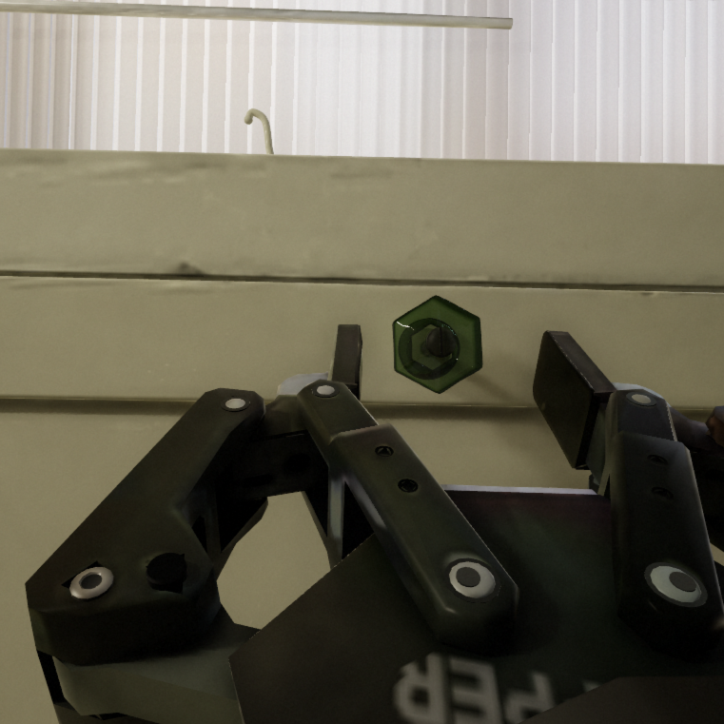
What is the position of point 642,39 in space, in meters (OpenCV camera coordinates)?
(0.269, -0.310, 0.548)

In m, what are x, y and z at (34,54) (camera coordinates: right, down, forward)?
(-0.324, -0.304, 0.550)

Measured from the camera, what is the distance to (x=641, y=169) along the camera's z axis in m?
0.210

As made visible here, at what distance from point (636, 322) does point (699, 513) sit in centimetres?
13.3

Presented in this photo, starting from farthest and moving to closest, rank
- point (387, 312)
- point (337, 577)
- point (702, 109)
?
point (702, 109) → point (387, 312) → point (337, 577)

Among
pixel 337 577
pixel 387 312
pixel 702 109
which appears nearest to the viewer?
pixel 337 577

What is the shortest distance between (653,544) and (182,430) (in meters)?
0.079

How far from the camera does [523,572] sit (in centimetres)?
8.2

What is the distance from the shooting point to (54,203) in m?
0.203

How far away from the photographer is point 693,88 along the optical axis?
54.6cm

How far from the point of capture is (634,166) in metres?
0.210

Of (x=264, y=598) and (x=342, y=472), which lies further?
(x=264, y=598)

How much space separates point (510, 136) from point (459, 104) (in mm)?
58

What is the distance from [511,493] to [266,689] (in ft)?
0.169

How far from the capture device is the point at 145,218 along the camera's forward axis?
0.204 meters

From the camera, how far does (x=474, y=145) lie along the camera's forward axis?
0.547m

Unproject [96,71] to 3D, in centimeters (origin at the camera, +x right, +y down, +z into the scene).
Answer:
(-26.3, -28.7, 55.2)

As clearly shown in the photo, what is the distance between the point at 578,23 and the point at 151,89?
41.9 centimetres

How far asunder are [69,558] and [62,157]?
176 mm

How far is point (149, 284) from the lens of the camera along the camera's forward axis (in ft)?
0.650

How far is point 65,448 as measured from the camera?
0.674ft

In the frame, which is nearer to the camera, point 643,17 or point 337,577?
point 337,577
